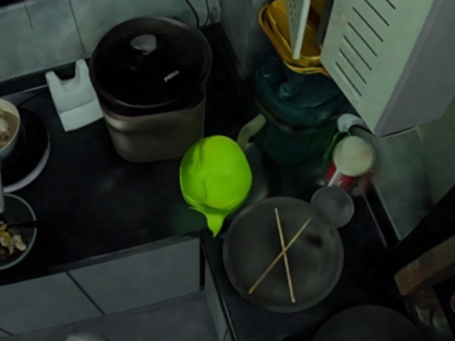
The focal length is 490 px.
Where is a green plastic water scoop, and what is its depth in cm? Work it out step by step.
Position in the image: (208, 176)
Edge pixels: (190, 147), (239, 207)
Apparent size = sqrt((239 - 190)^2 + (207 - 147)^2) = 77 px
Real size ≈ 19.9 cm
Depth = focal length * real size / apparent size = 490 * 19.9 / 77 = 126.6 cm
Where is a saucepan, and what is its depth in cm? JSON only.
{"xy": [18, 130], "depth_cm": 121.4}
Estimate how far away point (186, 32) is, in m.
1.20
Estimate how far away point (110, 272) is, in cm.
136.2
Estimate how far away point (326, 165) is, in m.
1.26
